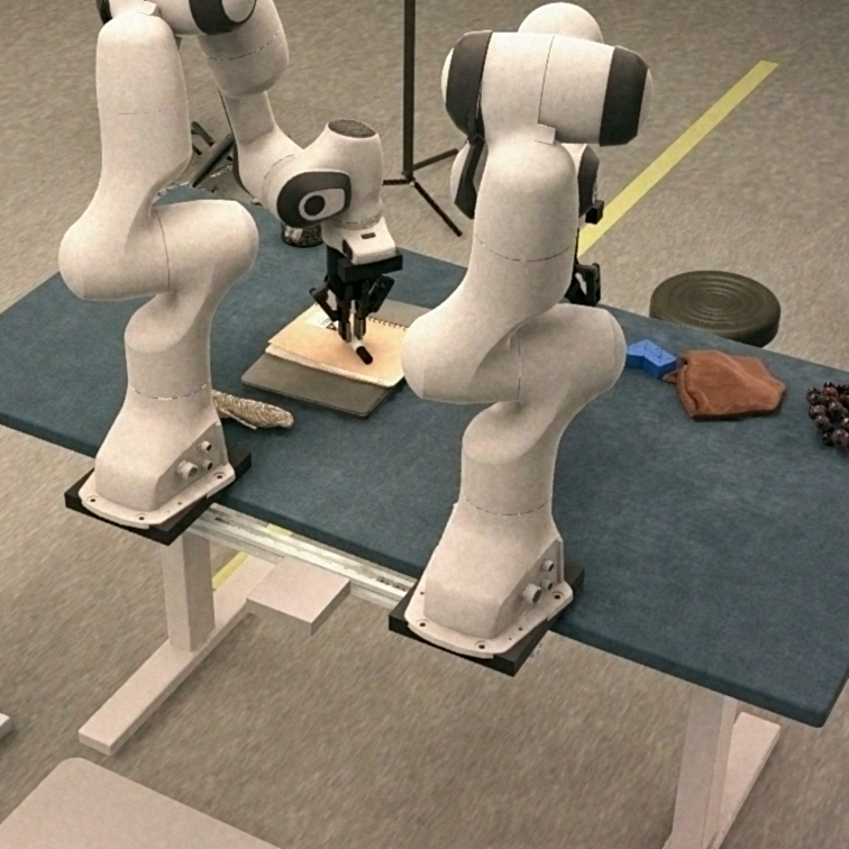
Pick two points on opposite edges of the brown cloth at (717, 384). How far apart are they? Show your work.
True size ≈ 15.9 cm
Edges: (675, 384), (785, 384)
Size in the image = 785 − 675 = 110 px
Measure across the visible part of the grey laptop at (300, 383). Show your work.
True size ≈ 21.9 cm
Edges: (243, 374), (387, 398)
Size in the image = √((387 − 243)² + (398 − 374)²) = 146 px
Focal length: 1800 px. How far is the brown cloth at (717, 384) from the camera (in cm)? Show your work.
Distance = focal length × true size ÷ size in the image = 1800 × 15.9 ÷ 110 = 260.2 cm
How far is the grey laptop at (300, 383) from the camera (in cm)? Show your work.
Distance = focal length × true size ÷ size in the image = 1800 × 21.9 ÷ 146 = 270.0 cm
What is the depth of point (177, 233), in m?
2.253
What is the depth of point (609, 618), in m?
2.224
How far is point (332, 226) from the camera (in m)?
2.561
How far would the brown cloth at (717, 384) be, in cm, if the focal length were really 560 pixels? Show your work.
Distance = focal length × true size ÷ size in the image = 560 × 15.9 ÷ 110 = 80.9 cm
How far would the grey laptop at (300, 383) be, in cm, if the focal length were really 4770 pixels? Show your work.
Distance = focal length × true size ÷ size in the image = 4770 × 21.9 ÷ 146 = 715.5 cm
